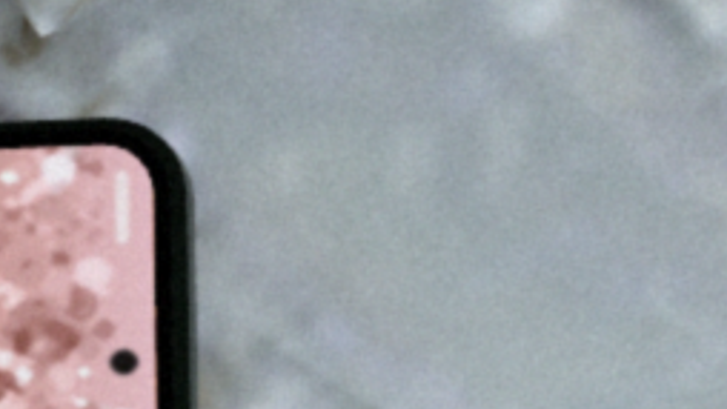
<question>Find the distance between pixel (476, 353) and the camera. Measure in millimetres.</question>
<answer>Roughly 390 mm.</answer>
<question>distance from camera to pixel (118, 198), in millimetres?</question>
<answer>Estimated at 185 mm.</answer>
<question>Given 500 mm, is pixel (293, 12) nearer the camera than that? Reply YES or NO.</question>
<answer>YES</answer>
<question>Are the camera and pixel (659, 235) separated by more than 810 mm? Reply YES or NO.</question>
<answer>NO</answer>
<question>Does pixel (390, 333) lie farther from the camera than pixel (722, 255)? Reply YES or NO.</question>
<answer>YES</answer>
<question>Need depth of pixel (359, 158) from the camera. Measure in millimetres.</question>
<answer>Maybe 336 mm.</answer>
